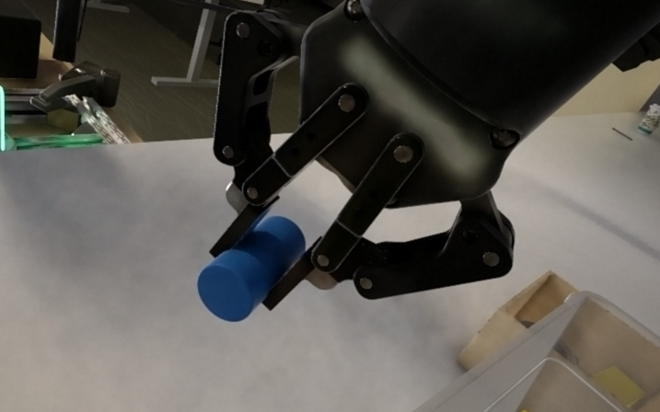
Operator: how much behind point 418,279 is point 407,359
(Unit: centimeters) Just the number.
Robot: 20.8
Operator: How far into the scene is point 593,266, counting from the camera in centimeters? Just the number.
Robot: 71.3
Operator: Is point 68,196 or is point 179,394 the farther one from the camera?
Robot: point 68,196
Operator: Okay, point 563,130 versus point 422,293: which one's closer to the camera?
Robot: point 422,293
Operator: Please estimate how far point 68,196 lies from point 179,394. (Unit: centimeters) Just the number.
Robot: 20.8
